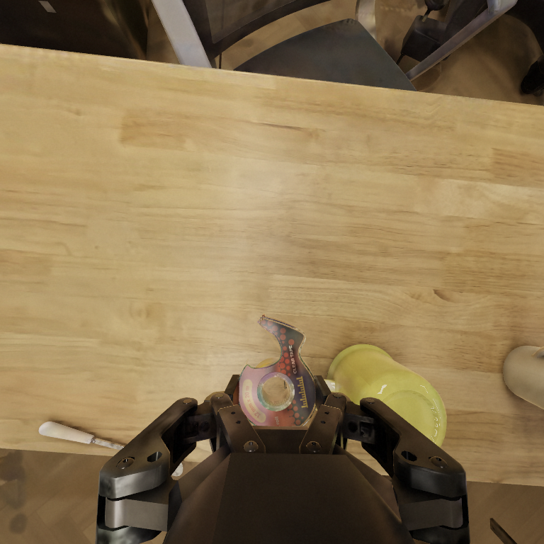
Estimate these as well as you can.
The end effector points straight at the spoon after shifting 10.4 inches to the left and 3.2 inches down.
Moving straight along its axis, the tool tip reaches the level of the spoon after 2.9 inches.
